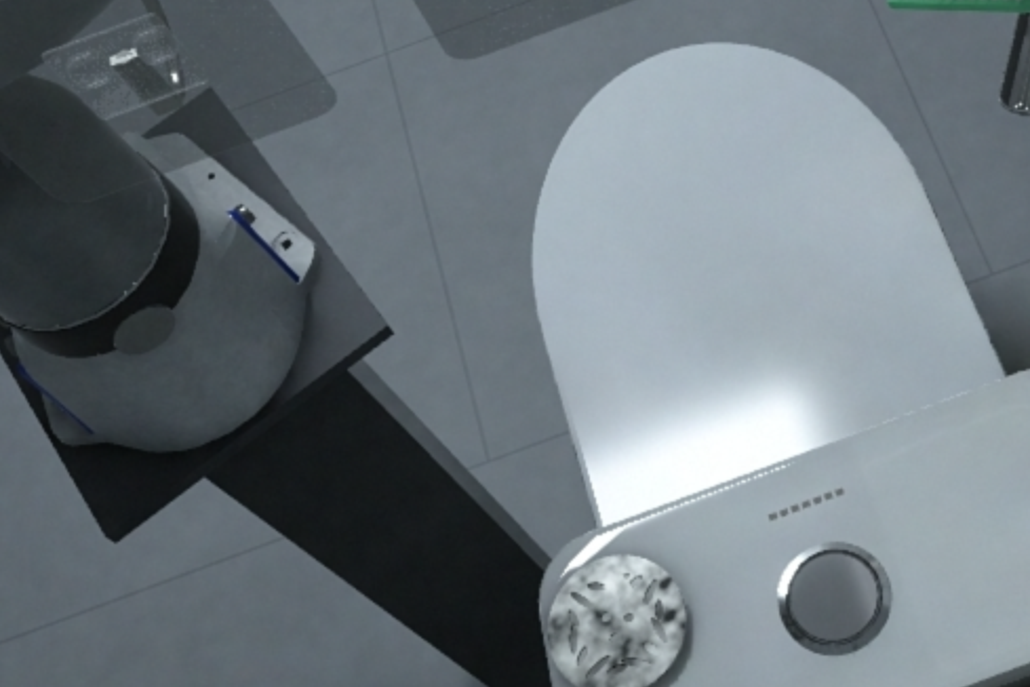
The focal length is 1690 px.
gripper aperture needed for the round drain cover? 3.2 inches
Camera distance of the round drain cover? 38.3 inches
